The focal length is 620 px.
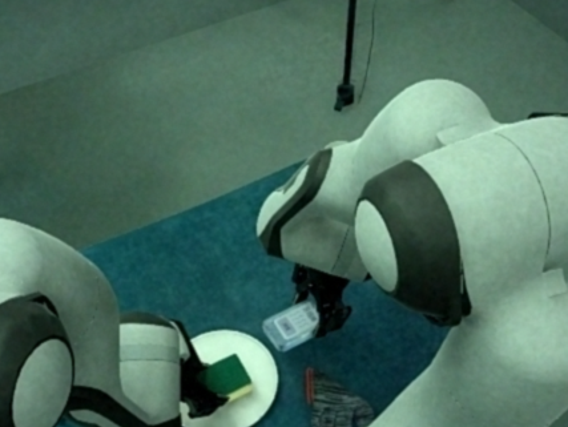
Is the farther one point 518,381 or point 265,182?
point 265,182

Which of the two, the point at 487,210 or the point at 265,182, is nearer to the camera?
the point at 487,210

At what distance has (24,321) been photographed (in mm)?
401

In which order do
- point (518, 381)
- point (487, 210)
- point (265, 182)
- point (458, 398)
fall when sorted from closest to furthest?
point (487, 210), point (518, 381), point (458, 398), point (265, 182)

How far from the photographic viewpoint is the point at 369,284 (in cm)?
120.9

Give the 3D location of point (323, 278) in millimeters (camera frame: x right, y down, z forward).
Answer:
(62, 102, 960)

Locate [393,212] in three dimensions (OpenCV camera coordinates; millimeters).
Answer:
(71, 0, 404)

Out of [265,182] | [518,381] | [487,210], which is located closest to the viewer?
[487,210]

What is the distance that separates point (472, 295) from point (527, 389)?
0.267ft

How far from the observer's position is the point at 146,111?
268.8 centimetres

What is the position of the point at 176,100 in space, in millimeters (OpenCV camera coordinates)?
(-459, -476, 2725)

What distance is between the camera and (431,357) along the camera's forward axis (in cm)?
110.0

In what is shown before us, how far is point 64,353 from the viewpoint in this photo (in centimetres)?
42.2

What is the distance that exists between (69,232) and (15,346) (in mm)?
1983

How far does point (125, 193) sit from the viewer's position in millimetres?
2385

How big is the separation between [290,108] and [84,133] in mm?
854

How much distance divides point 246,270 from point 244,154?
129.9cm

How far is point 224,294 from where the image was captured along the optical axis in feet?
3.962

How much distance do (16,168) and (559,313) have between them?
243.0cm

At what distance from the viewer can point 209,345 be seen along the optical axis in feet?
3.691

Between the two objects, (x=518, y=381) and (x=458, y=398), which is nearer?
(x=518, y=381)

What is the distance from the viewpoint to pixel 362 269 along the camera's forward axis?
0.804 m

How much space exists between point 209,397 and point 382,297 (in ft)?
1.288
